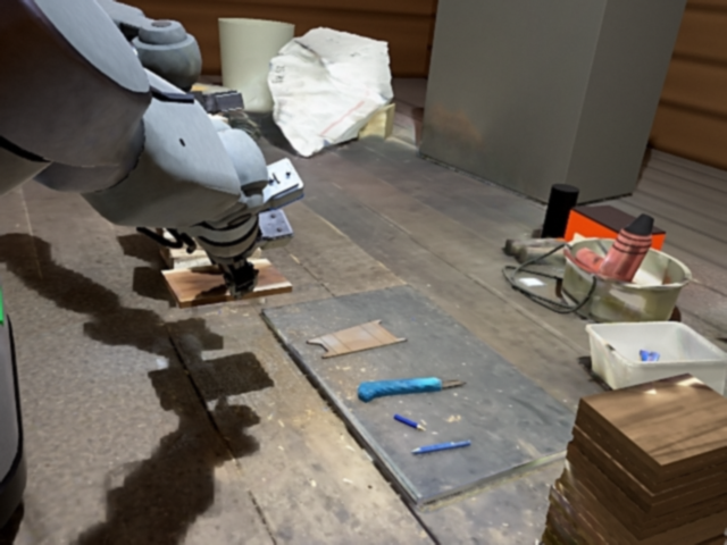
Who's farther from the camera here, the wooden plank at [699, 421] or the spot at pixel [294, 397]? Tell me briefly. Looks like the spot at pixel [294, 397].
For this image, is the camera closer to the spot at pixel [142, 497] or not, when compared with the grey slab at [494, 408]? Yes
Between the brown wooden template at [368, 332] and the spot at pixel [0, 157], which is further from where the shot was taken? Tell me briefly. Looks like the brown wooden template at [368, 332].
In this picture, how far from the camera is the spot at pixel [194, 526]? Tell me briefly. Close to 77.1 cm.
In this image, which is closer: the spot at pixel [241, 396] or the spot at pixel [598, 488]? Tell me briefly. Should be the spot at pixel [598, 488].
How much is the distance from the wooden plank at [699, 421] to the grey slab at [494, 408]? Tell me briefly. approx 37.9 cm
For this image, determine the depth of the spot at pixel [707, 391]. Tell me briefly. About 73.1 cm from the camera.
